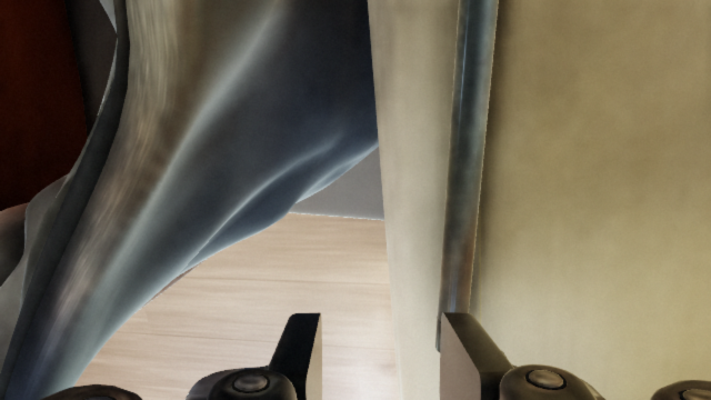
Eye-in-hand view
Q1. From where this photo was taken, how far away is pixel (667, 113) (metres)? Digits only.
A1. 0.111

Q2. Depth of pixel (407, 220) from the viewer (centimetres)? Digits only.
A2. 13.7

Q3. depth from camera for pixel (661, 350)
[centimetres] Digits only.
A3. 13.2

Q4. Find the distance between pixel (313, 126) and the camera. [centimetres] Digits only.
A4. 19.8

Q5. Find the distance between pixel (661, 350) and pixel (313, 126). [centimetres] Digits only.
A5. 13.0

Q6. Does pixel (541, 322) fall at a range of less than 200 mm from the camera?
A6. Yes

